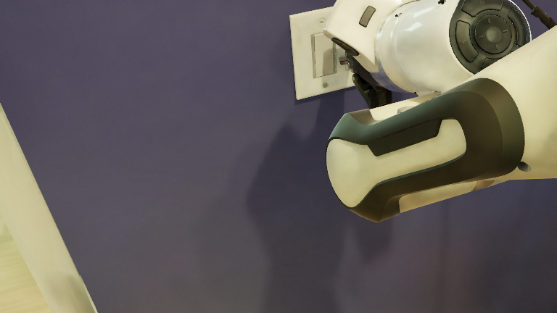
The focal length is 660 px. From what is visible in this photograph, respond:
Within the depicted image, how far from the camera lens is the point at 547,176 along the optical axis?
39.9 cm

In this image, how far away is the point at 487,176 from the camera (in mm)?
413

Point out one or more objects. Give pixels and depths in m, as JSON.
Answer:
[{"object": "light switch", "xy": [323, 69], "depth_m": 0.878}]

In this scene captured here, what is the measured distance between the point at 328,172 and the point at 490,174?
0.200 metres

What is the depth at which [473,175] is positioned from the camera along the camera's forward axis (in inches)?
16.43

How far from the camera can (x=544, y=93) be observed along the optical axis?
0.370m

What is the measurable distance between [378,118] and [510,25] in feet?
0.413

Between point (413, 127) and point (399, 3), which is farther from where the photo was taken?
point (399, 3)

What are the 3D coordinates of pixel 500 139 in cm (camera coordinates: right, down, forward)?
(13.0, -1.0, 38.6)

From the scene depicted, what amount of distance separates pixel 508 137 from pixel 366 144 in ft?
0.507

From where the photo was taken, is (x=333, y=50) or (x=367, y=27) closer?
(x=367, y=27)

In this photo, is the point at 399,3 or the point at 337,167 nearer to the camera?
the point at 337,167

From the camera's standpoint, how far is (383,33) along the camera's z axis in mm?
624

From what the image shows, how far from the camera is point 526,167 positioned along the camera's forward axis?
1.302 ft

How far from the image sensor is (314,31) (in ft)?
2.756

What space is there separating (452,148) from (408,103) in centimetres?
15.4

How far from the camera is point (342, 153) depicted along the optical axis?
55.7cm

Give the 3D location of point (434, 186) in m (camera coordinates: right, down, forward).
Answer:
(0.109, 0.021, 0.460)
